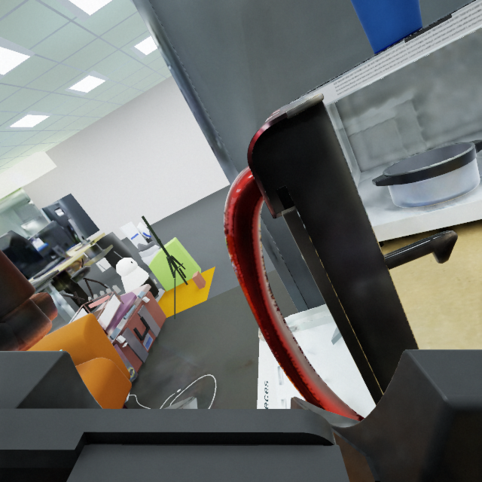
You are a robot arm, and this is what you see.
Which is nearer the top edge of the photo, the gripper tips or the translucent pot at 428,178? The translucent pot at 428,178.
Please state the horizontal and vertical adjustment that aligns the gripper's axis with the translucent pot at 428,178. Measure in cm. Right 26 cm; up 5 cm.
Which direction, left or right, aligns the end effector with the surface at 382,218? Right.
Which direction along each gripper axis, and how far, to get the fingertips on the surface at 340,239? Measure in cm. Right 4 cm; up 8 cm; forward 1 cm.
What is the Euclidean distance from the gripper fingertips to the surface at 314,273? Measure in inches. 3 in.
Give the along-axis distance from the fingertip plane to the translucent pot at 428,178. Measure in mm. 327 mm.
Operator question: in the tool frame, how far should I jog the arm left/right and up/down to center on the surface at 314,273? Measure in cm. Right 3 cm; up 7 cm.
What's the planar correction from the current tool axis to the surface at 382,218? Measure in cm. Right 23 cm; down 2 cm.
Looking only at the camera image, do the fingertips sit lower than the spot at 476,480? No.
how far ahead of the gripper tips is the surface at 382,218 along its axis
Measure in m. 0.38 m.
